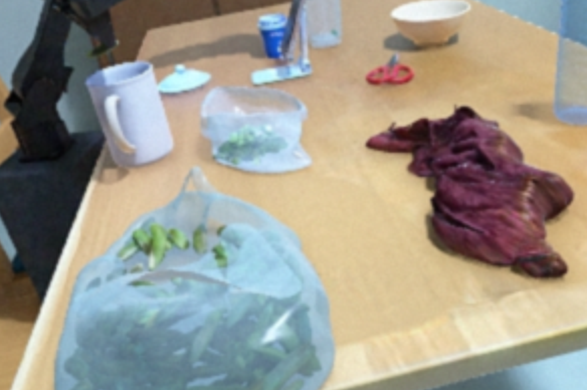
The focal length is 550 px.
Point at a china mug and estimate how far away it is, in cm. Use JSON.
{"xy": [137, 133], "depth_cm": 73.6}
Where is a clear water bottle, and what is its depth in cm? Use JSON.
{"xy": [573, 97], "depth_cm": 66.0}
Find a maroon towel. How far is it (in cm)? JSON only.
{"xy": [503, 193], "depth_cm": 49.6}
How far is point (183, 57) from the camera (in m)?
1.225
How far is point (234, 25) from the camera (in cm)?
142.2
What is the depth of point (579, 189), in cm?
55.8
